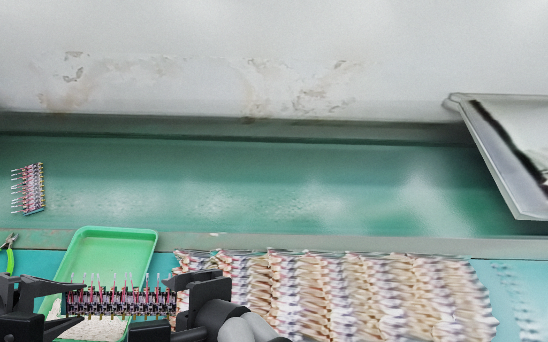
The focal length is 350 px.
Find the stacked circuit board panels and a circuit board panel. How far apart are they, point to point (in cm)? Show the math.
Stacked circuit board panels: at (383, 301), depth ≈ 61.5 cm
Circuit board panel: at (168, 302), depth ≈ 51.0 cm
Offset in the image plane ≈ 34.6 cm
Depth offset = 61.5 - 51.0 = 10.5 cm
Distance = √(offset in the image plane² + depth offset²) = √(34.6² + 10.5²) = 36.2 cm
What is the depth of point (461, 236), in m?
0.768
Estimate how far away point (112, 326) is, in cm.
59.6
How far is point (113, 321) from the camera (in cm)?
60.4
